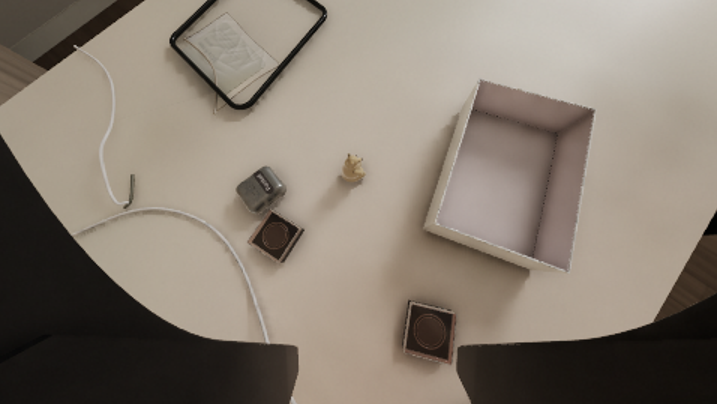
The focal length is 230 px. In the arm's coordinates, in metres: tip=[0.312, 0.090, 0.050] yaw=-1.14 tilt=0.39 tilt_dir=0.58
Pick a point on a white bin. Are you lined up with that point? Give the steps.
White bin: at (530, 144)
Going straight down, the gripper lands at: (374, 294)
Error right in the picture ≈ 0.183 m
Error up in the picture ≈ 0.164 m
Picture right, in the arm's axes = (cos(yaw), sin(yaw)) = (cos(-1.14), sin(-1.14)) = (0.418, -0.909)
Picture up, in the arm's axes = (-sin(yaw), cos(yaw)) = (0.909, 0.418)
Move = error right × picture right + error up × picture up = 0.183 × (0.418, -0.909) + 0.164 × (0.909, 0.418) = (0.226, -0.098) m
New position = tip + move = (0.312, 0.090) + (0.226, -0.098) = (0.538, -0.008) m
Length of the move = √(0.226² + (-0.098)²) = 0.246 m
Lined up (within 0.02 m)? 0.246 ≥ 0.02, so no
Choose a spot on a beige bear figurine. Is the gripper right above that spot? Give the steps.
Beige bear figurine: at (354, 162)
Going straight down, the gripper lands at: (374, 294)
Error right in the picture ≈ -0.018 m
Error up in the picture ≈ 0.131 m
Picture right, in the arm's axes = (cos(yaw), sin(yaw)) = (cos(-1.14), sin(-1.14)) = (0.418, -0.909)
Picture up, in the arm's axes = (-sin(yaw), cos(yaw)) = (0.909, 0.418)
Move = error right × picture right + error up × picture up = -0.018 × (0.418, -0.909) + 0.131 × (0.909, 0.418) = (0.112, 0.071) m
New position = tip + move = (0.312, 0.090) + (0.112, 0.071) = (0.424, 0.161) m
Length of the move = √(0.112² + 0.071²) = 0.133 m
Lined up (within 0.02 m)? 0.133 ≥ 0.02, so no
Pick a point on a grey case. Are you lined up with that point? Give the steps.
Grey case: at (270, 183)
Going straight down, the gripper lands at: (374, 294)
Error right in the picture ≈ -0.113 m
Error up in the picture ≈ 0.116 m
Picture right, in the arm's axes = (cos(yaw), sin(yaw)) = (cos(-1.14), sin(-1.14)) = (0.418, -0.909)
Picture up, in the arm's axes = (-sin(yaw), cos(yaw)) = (0.909, 0.418)
Move = error right × picture right + error up × picture up = -0.113 × (0.418, -0.909) + 0.116 × (0.909, 0.418) = (0.058, 0.151) m
New position = tip + move = (0.312, 0.090) + (0.058, 0.151) = (0.370, 0.241) m
Length of the move = √(0.058² + 0.151²) = 0.162 m
Lined up (within 0.02 m)? 0.162 ≥ 0.02, so no
